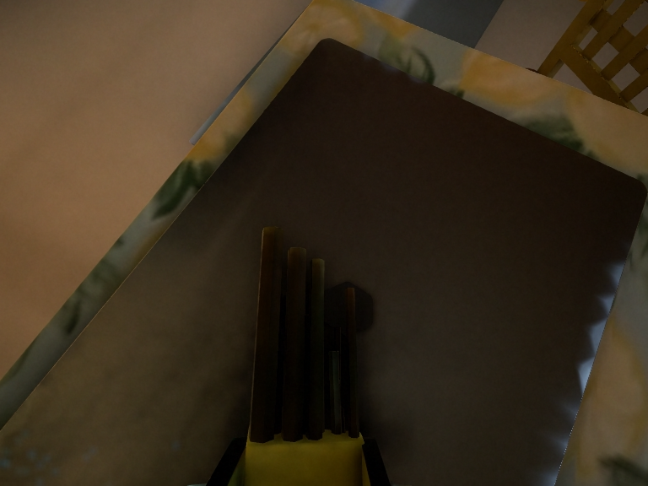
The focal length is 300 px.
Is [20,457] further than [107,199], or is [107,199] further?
[107,199]

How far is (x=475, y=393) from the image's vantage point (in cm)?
15.3

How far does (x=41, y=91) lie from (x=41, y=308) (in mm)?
869

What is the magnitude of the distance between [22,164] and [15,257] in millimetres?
358

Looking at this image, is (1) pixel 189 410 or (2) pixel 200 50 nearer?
(1) pixel 189 410

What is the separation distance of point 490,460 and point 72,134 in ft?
4.90

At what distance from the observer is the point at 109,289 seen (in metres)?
0.19

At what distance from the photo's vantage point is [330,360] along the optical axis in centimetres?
13.9

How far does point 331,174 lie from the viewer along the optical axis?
0.640 feet

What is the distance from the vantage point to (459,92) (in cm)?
23.2

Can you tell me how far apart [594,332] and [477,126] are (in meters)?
0.14

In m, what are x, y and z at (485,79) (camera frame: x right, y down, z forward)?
(0.126, -0.127, 0.235)

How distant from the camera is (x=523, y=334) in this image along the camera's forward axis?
162 mm

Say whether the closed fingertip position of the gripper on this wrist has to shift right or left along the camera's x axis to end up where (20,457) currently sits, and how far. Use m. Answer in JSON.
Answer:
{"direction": "left", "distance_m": 0.139}

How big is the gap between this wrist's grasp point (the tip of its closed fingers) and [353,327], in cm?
5.9

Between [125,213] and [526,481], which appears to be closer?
[526,481]

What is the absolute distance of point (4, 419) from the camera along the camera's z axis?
0.17 metres

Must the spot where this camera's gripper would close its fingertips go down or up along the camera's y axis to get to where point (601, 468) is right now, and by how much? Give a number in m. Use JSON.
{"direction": "down", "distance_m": 0.023}

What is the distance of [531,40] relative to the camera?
4.043 ft

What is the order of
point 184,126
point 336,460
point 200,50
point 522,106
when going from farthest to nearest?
1. point 200,50
2. point 184,126
3. point 522,106
4. point 336,460

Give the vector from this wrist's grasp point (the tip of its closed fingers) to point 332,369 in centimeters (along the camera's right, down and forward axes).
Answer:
(1.2, -3.6, 0.5)

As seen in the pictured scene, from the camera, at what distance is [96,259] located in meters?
0.97

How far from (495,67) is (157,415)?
12.84 inches

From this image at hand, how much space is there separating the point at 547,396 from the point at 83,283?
269 mm

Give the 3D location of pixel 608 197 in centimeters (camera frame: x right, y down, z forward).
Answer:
(17.6, -2.8, 18.7)

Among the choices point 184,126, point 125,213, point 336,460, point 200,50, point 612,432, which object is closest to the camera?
point 336,460

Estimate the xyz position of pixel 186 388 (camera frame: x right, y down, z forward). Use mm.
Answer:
(-70, 75, 155)
